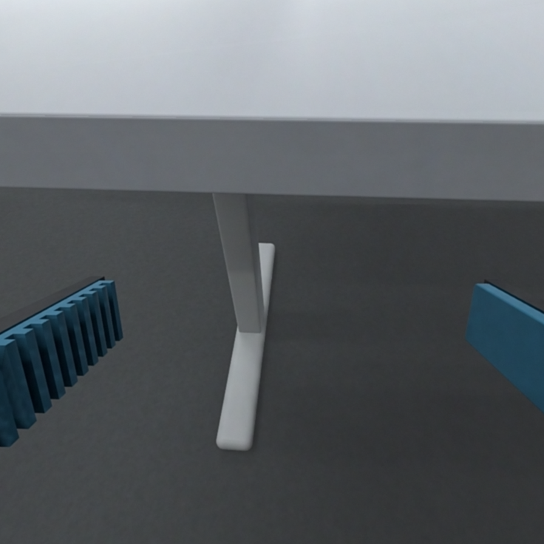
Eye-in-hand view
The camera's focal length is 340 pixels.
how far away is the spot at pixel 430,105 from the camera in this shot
9.5 cm

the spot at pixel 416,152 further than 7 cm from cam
yes

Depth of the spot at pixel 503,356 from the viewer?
7.0 cm

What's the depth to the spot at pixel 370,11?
18.9 cm

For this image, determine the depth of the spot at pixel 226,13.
19.4 cm

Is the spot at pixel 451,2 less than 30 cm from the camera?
yes

